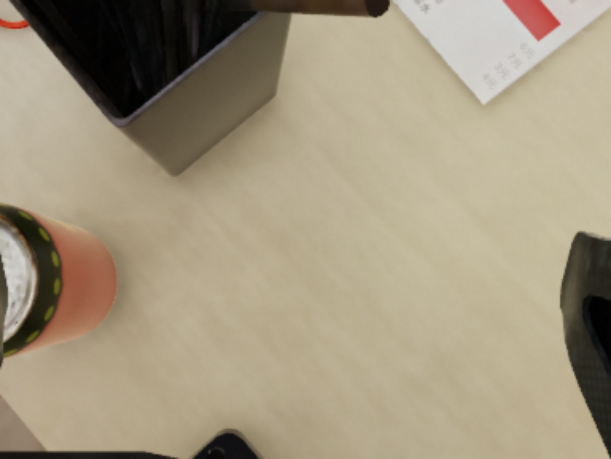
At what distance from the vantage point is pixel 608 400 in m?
0.089

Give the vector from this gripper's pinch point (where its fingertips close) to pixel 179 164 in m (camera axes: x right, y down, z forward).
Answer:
(-0.063, -0.041, 0.213)

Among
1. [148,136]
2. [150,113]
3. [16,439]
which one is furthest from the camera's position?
[16,439]

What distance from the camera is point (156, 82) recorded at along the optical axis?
28.0 cm

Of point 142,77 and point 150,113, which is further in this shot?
point 142,77

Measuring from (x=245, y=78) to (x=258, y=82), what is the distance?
0.83 inches

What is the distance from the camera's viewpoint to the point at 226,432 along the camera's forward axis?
11.66 inches

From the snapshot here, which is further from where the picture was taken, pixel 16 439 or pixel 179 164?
pixel 16 439

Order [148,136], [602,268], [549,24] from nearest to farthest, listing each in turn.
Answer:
[602,268]
[148,136]
[549,24]

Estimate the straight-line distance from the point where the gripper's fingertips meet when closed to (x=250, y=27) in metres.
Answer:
0.143

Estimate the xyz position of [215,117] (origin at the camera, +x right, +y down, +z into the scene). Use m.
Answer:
(-0.044, -0.055, 0.287)

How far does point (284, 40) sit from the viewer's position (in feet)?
0.862

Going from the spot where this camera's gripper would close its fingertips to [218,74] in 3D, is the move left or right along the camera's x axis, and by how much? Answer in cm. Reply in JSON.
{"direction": "left", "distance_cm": 3.0}

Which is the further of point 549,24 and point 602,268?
point 549,24

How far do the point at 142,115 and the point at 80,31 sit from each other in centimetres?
11.6

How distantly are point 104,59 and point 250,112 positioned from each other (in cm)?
9.0

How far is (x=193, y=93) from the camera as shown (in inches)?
9.18

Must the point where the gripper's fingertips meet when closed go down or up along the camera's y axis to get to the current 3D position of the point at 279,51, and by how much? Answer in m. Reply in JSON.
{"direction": "up", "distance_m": 0.088}

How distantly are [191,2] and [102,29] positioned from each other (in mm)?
71

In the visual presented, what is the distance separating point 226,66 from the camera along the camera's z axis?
9.25 inches

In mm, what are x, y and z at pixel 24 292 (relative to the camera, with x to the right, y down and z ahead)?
(-105, 24, 216)

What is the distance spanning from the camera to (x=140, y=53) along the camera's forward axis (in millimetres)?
266

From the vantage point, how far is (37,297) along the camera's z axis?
21.8 centimetres

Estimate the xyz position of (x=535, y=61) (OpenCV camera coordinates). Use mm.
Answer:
(132, -97, 353)

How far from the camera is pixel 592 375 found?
93 mm

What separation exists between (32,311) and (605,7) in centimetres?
35.3

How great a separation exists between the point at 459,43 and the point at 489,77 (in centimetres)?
2.6
